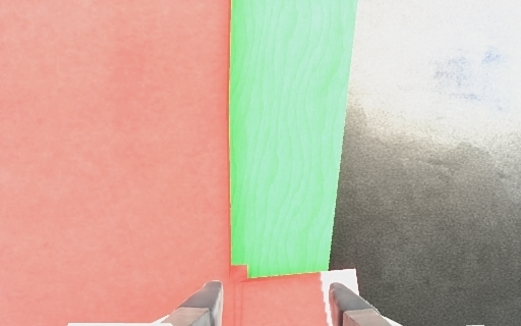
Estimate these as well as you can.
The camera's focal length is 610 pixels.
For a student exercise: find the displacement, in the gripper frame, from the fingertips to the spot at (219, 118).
23 millimeters left, 50 millimeters up and 67 millimeters forward.
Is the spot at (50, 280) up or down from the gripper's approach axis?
It's down.
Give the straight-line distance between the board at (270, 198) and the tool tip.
67 millimeters.
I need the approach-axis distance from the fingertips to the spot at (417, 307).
The spot at (417, 307) is 127 millimeters ahead.
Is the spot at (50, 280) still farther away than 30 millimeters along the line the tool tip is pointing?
yes
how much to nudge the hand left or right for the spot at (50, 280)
Probably 95 millimeters left.
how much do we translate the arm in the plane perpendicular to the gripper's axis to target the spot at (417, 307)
Shift it 86 millimeters right and 73 millimeters down.
